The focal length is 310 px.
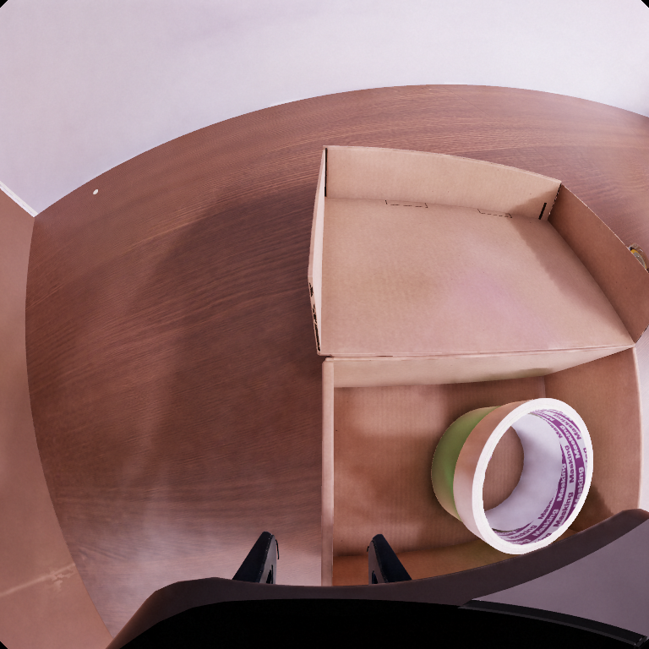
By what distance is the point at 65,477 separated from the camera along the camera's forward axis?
0.626ft

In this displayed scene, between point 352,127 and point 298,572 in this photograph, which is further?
point 352,127

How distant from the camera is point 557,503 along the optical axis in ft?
0.446

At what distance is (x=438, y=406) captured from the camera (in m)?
0.212

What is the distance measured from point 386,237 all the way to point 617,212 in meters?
0.401

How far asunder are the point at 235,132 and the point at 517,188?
0.295 m

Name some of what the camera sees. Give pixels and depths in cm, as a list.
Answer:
- green tape roll [519, 515]: 15.7 cm

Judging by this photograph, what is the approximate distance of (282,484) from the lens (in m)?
0.198

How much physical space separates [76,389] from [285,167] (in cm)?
28.9

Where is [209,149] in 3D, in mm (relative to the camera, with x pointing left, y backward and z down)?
(128, -293, -194)

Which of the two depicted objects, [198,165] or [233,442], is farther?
[198,165]

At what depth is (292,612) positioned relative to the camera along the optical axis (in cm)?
1.2

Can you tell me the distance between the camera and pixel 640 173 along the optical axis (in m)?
0.318

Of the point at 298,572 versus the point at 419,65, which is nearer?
the point at 298,572

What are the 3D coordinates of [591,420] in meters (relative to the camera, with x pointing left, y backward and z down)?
(-0.185, -0.154, 0.066)

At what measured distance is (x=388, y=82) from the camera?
32.4cm

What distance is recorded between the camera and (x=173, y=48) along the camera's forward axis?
0.643 feet

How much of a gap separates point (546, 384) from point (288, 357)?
0.699 ft
